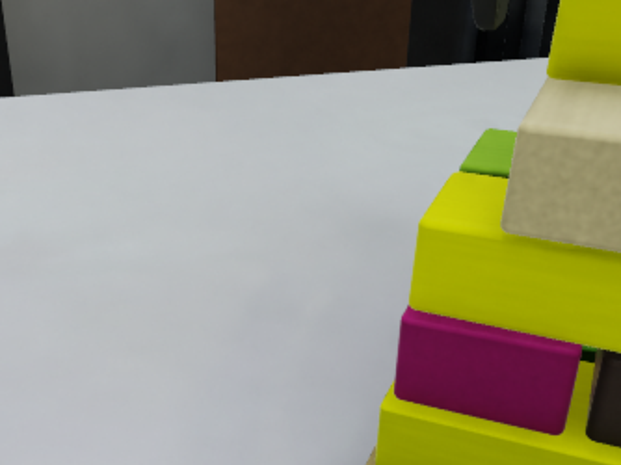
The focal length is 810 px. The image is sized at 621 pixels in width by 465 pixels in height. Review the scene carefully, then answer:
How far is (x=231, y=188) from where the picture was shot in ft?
1.044

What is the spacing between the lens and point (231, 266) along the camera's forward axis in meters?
0.252

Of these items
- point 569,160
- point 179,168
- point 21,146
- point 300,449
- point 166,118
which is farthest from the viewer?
point 166,118

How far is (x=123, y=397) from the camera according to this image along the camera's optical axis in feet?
0.605

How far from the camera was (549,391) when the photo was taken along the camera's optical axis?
12.5 centimetres

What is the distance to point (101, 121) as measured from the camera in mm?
406

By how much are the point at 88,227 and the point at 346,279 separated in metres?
0.095

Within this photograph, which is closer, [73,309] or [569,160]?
[569,160]

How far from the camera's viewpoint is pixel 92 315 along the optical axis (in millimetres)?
220

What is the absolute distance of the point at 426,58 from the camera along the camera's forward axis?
70.6cm

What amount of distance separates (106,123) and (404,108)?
0.152m

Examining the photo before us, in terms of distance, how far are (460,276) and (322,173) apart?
21.5cm

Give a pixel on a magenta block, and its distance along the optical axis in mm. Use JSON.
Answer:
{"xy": [515, 387], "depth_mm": 126}

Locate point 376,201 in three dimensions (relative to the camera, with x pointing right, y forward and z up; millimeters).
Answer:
(24, 308, 11)

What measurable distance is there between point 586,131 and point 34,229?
21.1 centimetres

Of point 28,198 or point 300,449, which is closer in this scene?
point 300,449

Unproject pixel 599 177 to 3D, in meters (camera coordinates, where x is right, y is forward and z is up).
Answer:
(0.037, 0.112, 0.007)

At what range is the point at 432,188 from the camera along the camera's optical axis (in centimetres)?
32.3
